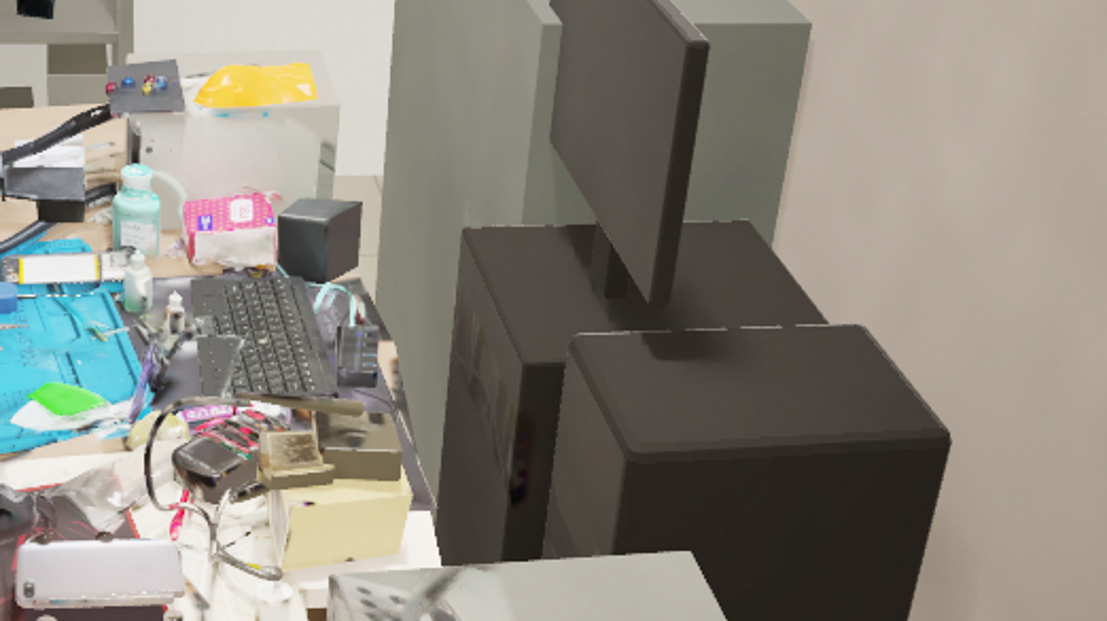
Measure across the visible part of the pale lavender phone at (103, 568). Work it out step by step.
Actual span ~ 14.8 cm
Edges: (17, 572), (182, 566)
Span in the image = sqrt((182 - 17)**2 + (572 - 566)**2) = 165 px
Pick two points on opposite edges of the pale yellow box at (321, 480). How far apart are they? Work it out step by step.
Actual span ~ 16.5 cm
Edges: (316, 567), (327, 398)
Span in the image = sqrt((327 - 316)**2 + (567 - 398)**2) = 169 px
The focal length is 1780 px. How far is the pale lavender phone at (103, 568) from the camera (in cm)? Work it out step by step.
Distance from the camera = focal length * actual span / span in the image = 1780 * 14.8 / 165 = 159.7 cm
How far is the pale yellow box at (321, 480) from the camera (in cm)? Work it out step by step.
Distance from the camera = focal length * actual span / span in the image = 1780 * 16.5 / 169 = 173.8 cm
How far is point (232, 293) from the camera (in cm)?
216.0
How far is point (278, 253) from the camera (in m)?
2.216
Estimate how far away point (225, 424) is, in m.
1.858
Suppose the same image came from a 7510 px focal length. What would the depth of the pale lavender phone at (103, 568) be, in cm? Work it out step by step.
Distance from the camera = focal length * actual span / span in the image = 7510 * 14.8 / 165 = 673.6 cm
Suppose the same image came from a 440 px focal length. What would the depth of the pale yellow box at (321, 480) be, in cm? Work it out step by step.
Distance from the camera = focal length * actual span / span in the image = 440 * 16.5 / 169 = 43.0 cm
